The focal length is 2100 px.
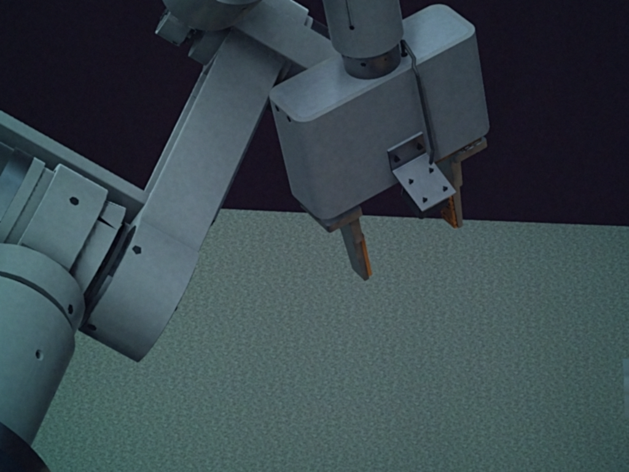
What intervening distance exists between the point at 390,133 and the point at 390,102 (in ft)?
0.075

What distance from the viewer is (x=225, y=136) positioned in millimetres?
1457

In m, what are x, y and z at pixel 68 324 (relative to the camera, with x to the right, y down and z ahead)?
(-0.154, 0.055, 1.315)

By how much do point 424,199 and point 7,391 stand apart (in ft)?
0.976

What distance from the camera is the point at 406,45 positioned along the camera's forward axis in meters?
1.331

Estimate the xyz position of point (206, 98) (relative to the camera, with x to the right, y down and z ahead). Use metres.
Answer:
(-0.076, -0.096, 1.465)

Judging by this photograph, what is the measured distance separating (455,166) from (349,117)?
12.0 centimetres

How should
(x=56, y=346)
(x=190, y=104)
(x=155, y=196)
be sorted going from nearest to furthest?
(x=56, y=346) < (x=155, y=196) < (x=190, y=104)

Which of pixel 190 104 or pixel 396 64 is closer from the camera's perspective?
pixel 396 64

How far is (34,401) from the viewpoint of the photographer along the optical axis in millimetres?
1274

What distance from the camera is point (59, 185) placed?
1354 millimetres

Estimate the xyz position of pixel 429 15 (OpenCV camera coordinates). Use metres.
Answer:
(0.075, -0.144, 1.369)

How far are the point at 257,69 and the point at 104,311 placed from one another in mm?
236

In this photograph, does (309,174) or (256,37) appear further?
(256,37)

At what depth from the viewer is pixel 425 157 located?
1.372 meters

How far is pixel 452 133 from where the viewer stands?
1.380 m

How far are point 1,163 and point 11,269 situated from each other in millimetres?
79

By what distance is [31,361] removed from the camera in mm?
1277

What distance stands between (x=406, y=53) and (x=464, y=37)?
3.9 centimetres

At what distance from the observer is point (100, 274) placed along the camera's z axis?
4.513 feet

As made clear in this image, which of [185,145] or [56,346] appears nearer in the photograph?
[56,346]

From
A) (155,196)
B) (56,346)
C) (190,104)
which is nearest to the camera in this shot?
(56,346)

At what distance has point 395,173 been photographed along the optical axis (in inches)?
53.74
